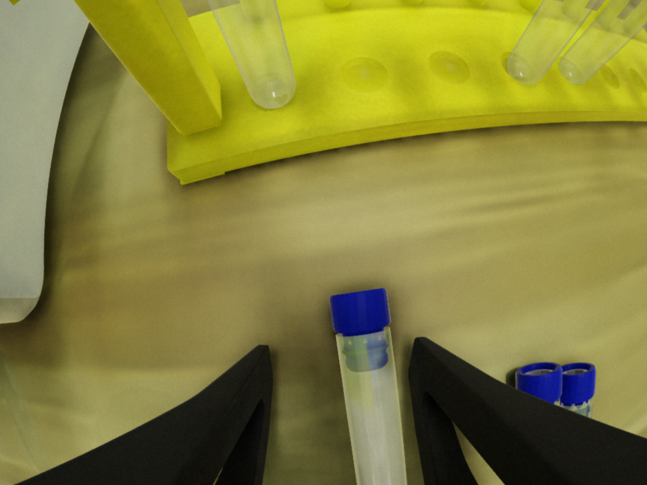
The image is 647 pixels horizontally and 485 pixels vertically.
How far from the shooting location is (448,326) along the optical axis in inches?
3.73

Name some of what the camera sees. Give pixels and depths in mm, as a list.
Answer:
- clear test tube (257, 48): 68 mm

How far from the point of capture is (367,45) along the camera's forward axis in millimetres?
99

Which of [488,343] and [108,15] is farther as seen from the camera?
[488,343]

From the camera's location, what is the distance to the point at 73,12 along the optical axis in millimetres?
102

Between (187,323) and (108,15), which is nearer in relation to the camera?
(108,15)

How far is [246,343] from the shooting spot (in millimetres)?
95

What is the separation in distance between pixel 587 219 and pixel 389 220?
0.09 meters

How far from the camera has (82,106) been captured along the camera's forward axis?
113mm

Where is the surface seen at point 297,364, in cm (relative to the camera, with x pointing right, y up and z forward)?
(-0.8, -3.7, 9.4)

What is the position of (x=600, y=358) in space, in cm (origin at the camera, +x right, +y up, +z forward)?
(11.0, -4.6, 9.0)

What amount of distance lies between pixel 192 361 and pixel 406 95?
11.1 centimetres

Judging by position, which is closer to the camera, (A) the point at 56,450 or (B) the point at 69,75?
(A) the point at 56,450

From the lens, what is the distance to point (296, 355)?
9.4cm

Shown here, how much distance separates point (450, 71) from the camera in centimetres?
10.1

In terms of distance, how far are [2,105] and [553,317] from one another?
216 mm

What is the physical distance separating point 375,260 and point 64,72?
16.7cm

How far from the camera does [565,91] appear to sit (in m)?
0.10
